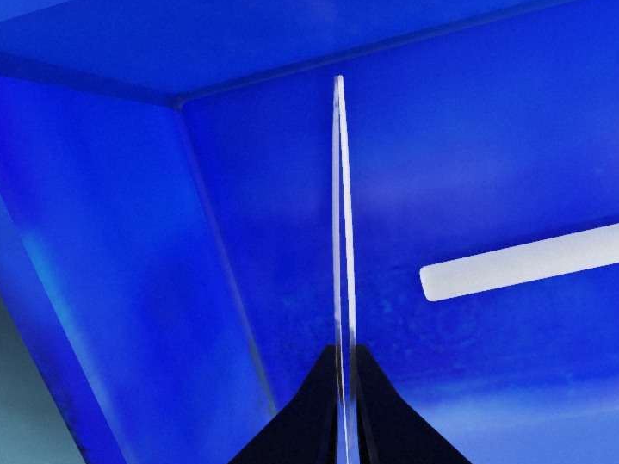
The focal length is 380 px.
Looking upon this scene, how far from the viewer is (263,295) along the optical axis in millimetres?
123

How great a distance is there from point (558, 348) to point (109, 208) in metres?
0.13

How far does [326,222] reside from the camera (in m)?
0.12

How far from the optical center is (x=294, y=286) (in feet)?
0.40

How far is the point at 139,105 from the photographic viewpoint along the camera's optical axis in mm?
93

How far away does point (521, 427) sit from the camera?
0.418ft

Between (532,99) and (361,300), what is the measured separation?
0.07m

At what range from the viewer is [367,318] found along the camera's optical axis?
122 mm

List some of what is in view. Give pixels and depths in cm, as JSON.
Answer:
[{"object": "silver metal tweezers", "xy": [335, 241], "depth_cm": 9.5}]

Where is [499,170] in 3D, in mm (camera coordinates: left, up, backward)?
(-54, 17, -106)

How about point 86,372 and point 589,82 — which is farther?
point 589,82

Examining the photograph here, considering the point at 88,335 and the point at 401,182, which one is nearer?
the point at 88,335

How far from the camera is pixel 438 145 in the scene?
106mm

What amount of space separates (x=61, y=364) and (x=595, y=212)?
133 millimetres

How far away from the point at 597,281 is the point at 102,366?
13.2cm

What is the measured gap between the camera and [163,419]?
7.8 centimetres

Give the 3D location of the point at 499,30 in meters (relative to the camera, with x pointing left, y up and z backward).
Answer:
(-0.049, 0.052, -0.097)
